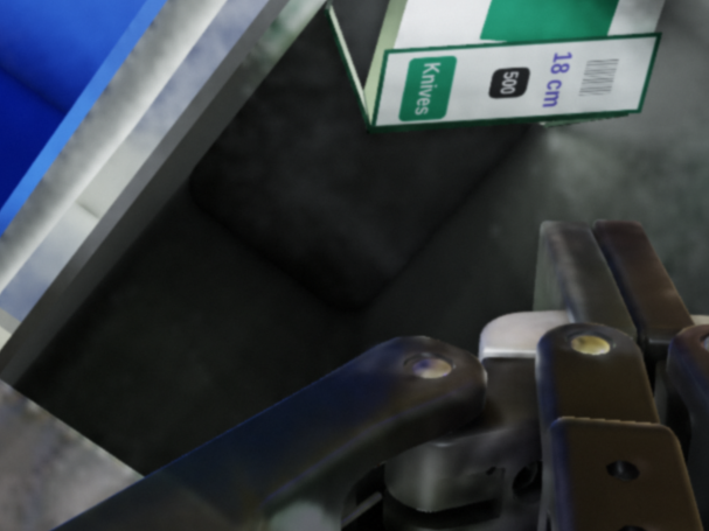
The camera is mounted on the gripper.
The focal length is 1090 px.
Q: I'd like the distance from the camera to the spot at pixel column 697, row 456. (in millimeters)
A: 117 millimeters
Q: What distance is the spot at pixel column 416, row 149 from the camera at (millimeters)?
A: 852 millimeters
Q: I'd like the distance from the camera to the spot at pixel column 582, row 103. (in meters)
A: 0.612 meters
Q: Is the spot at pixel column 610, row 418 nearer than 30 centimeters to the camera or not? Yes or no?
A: yes
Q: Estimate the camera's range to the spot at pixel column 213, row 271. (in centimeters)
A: 82.8 centimeters
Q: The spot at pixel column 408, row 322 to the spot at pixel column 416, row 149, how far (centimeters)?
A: 14.7 centimeters
